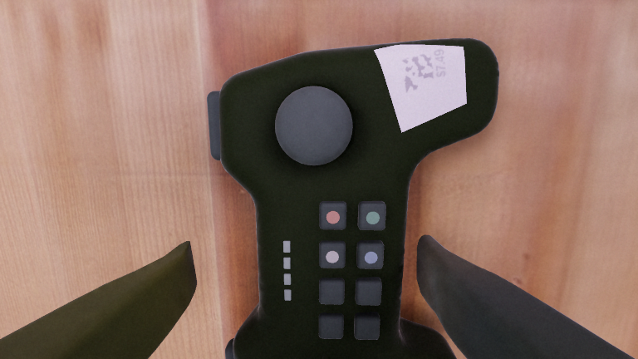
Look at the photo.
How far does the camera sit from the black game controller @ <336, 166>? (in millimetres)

Estimated at 86 mm.

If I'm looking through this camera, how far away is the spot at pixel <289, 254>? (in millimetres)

That's 93 mm.

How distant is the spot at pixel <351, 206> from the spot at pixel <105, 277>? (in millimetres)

~140 mm

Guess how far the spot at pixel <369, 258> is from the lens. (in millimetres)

Looks like 89 mm.

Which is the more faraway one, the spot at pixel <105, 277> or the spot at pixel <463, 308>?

The spot at pixel <105, 277> is deeper.

